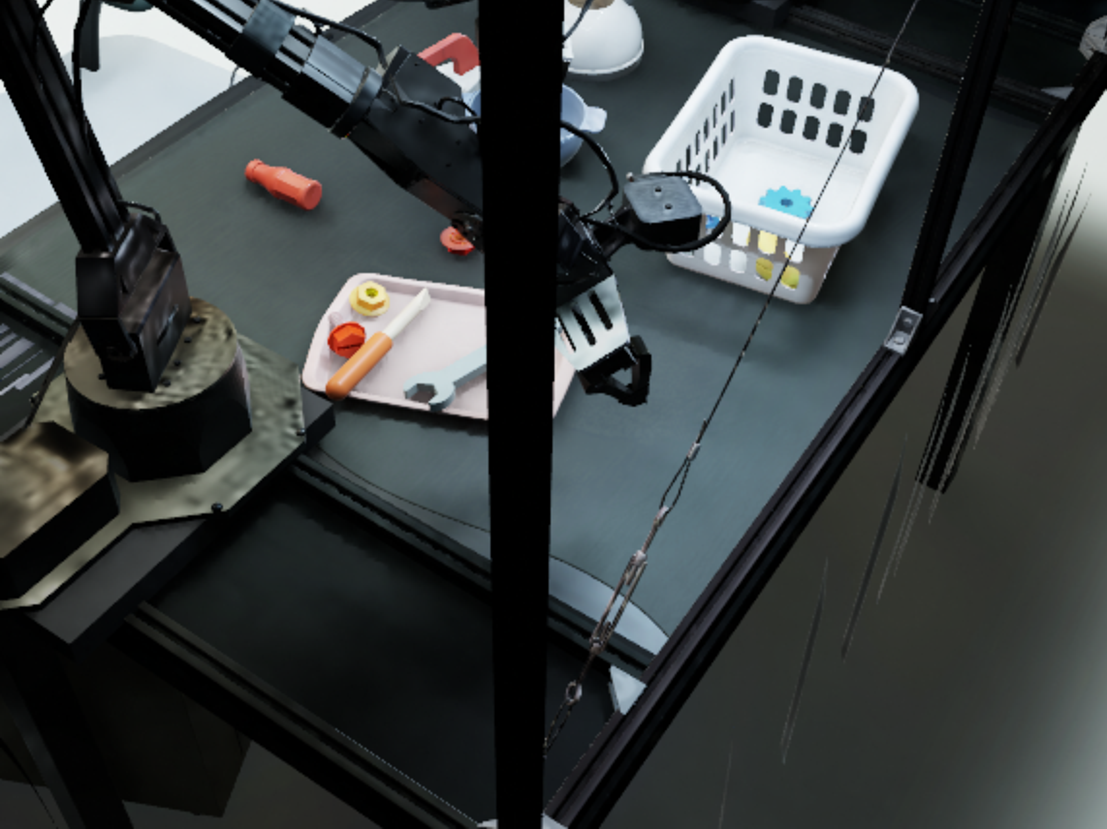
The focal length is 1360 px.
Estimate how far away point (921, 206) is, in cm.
136.8
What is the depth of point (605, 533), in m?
1.056
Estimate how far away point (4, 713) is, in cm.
153.3
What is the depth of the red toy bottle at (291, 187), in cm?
132.6
